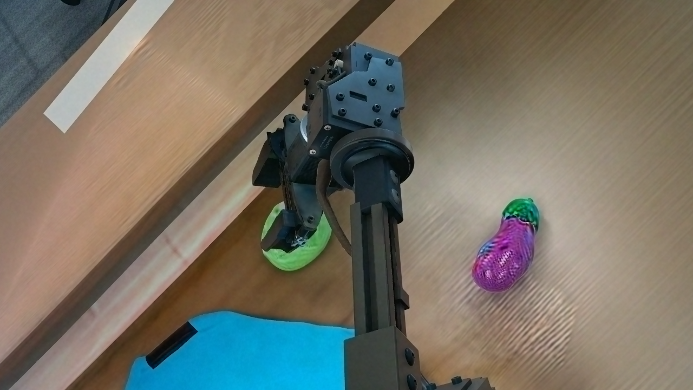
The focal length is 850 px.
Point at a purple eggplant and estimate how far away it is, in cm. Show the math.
Position in the image: (523, 221)
Edges: (485, 290), (536, 206)
Size in the image = sqrt((536 - 485)^2 + (290 - 206)^2) = 98 px
Actual size: about 7.1 cm
Depth = focal length * actual size / size in the image = 850 * 7.1 / 98 = 61.6 cm
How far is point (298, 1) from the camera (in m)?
0.633
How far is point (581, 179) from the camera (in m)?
0.610
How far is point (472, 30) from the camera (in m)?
0.712
